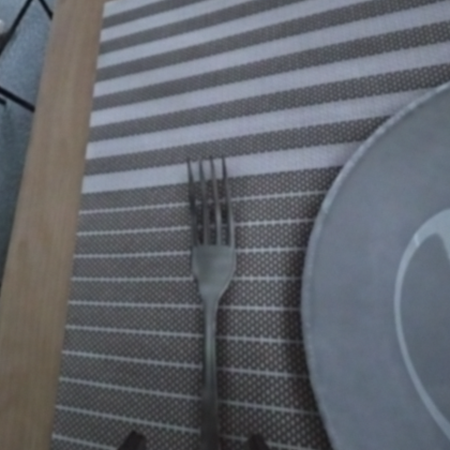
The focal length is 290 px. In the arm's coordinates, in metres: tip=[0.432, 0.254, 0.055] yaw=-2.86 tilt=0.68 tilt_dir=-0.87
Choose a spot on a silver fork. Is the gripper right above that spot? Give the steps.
Silver fork: at (214, 280)
Going straight down, the gripper lands at: (213, 400)
Gap right in the image ≈ 0.000 m
Gap up in the image ≈ 0.048 m
Image right, in the arm's axes = (cos(yaw), sin(yaw)) = (cos(-2.86), sin(-2.86)) = (-0.961, -0.278)
Image up, in the arm's axes = (-sin(yaw), cos(yaw)) = (0.278, -0.961)
Move = gap right × image right + gap up × image up = 0.000 × (-0.961, -0.278) + 0.048 × (0.278, -0.961) = (0.013, -0.046) m
Goal = tip + move = (0.432, 0.254) + (0.013, -0.046) = (0.445, 0.208) m
Distance to move = √(0.013² + (-0.046)²) = 0.048 m
Lined up (within 0.02 m)? 0.048 ≥ 0.02, so no
